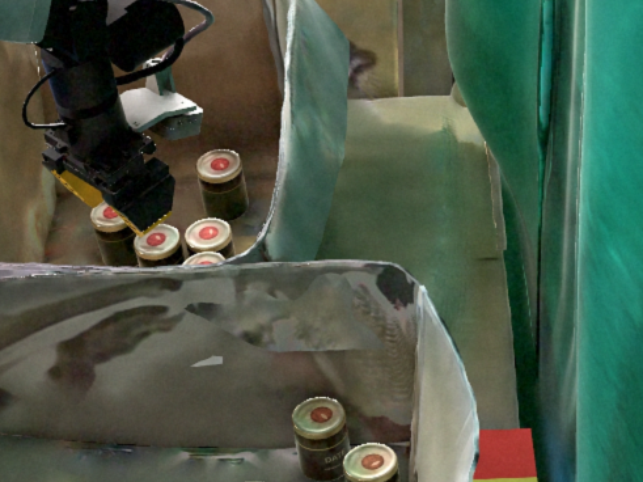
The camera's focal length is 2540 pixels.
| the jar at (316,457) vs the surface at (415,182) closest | jar at (316,457) |
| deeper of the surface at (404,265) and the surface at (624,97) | surface at (404,265) |
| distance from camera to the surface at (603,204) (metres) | 1.7 |
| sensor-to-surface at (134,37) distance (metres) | 2.2 |
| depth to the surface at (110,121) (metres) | 2.2 |
